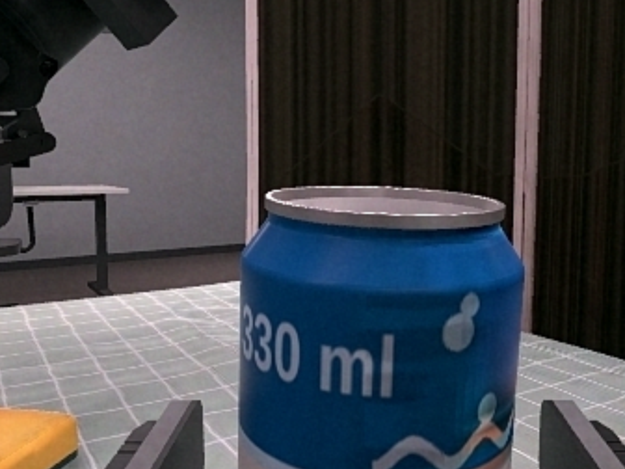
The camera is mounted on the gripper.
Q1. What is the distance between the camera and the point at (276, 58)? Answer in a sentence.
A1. The depth at the point at (276, 58) is 102.8 cm.

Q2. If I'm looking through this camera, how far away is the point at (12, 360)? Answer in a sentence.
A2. From where the picture was taken, the point at (12, 360) is about 61.7 cm away.

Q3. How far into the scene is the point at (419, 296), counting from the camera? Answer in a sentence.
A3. The camera's distance to the point at (419, 296) comes out to 11.5 cm.

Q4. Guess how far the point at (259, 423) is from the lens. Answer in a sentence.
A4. Along the camera's viewing axis, the point at (259, 423) is 13.3 cm out.

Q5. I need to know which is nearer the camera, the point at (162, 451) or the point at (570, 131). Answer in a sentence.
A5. For the point at (162, 451) versus the point at (570, 131), closer to the camera is the point at (162, 451).

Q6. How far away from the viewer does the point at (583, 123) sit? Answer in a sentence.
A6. The depth at the point at (583, 123) is 93.3 cm.

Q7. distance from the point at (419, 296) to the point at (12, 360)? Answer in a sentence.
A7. The direct distance between the point at (419, 296) and the point at (12, 360) works out to 59.4 cm.

